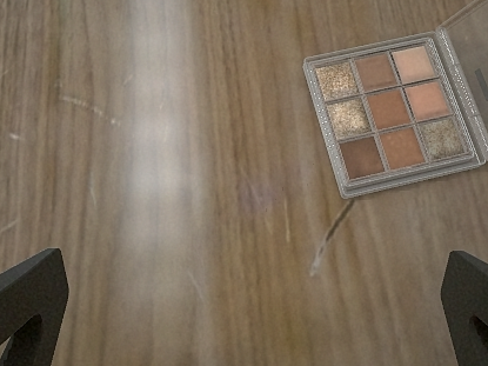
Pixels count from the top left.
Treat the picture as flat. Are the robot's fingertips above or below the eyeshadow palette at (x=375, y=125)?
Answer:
Below.
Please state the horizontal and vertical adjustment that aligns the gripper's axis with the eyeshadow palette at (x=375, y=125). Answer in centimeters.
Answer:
5.5 centimeters right; 1.4 centimeters down.
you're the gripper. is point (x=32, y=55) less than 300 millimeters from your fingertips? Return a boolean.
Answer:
True
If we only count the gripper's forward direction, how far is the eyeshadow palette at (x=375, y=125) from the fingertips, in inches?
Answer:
4.4 inches.
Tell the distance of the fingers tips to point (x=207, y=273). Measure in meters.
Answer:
0.096 meters.
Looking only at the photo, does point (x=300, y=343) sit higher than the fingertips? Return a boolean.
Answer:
False.
